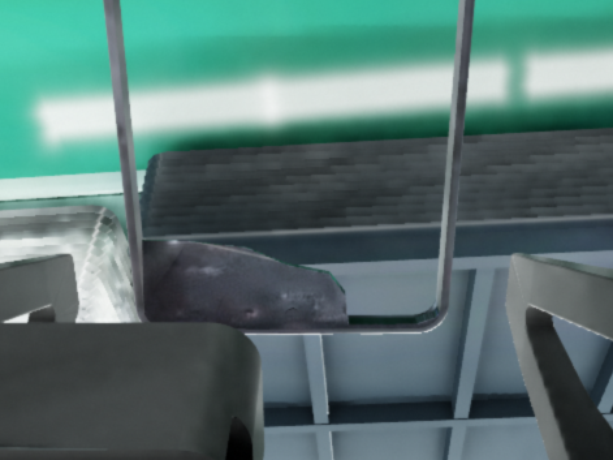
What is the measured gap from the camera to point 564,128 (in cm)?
44.5

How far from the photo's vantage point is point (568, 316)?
12.9 cm

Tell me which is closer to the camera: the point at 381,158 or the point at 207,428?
the point at 207,428

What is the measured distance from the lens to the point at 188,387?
7.3cm

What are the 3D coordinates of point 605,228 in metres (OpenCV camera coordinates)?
(0.160, -0.001, 0.381)

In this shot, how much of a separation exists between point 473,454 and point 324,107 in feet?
1.053

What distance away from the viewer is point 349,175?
16.42 inches

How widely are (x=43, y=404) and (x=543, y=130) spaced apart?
0.420 metres

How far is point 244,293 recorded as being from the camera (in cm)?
17.9

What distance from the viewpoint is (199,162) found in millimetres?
436

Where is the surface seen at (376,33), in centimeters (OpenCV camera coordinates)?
(3.9, -10.9, 39.5)

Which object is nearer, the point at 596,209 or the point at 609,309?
the point at 609,309

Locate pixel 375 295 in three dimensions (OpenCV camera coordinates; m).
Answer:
(0.041, 0.039, 0.431)

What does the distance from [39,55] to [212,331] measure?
1.214ft

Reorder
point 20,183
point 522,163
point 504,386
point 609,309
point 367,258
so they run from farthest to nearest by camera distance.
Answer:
point 504,386
point 20,183
point 522,163
point 367,258
point 609,309

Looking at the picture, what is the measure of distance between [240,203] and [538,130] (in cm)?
19.3

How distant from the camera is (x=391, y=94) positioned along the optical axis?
0.426m

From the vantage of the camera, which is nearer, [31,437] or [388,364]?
[31,437]

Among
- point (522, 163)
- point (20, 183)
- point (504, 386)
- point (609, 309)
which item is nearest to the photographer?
point (609, 309)

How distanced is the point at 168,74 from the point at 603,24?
0.809 ft

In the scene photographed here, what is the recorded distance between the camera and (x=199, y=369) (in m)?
0.076

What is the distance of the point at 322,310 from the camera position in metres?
0.180

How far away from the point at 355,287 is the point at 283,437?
0.192 m
